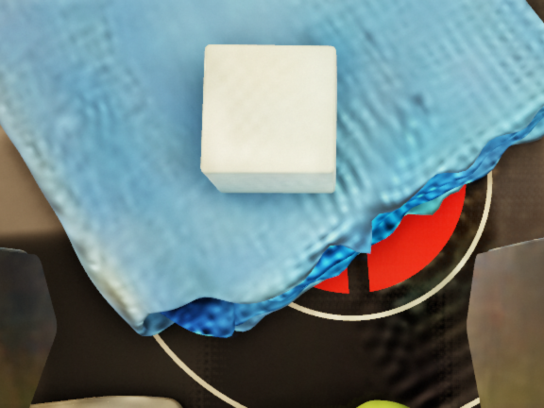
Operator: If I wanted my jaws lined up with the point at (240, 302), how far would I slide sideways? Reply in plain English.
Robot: Roughly 10 mm to the left for the point at (240, 302).
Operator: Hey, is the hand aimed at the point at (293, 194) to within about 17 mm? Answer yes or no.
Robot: No.
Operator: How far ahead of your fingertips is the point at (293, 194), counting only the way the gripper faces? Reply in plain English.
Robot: Roughly 69 mm ahead of the tips.
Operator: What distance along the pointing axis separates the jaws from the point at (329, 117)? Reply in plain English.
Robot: 60 mm forward.
